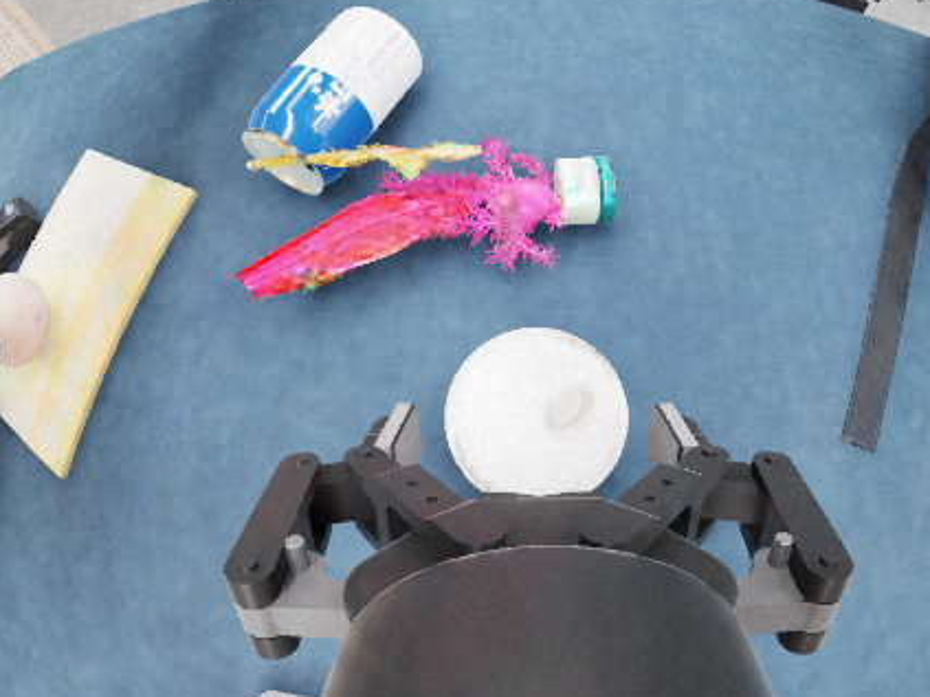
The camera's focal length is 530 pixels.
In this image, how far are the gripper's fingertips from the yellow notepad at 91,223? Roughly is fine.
35 centimetres

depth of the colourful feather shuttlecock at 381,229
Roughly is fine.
25 centimetres

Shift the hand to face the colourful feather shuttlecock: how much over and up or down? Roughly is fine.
Left 7 centimetres; up 7 centimetres

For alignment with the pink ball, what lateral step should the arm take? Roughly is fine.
Left 33 centimetres

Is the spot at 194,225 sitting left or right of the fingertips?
Left

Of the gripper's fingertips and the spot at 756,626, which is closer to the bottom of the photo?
The spot at 756,626

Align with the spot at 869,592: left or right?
Right

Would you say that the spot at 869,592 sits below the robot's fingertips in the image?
Yes

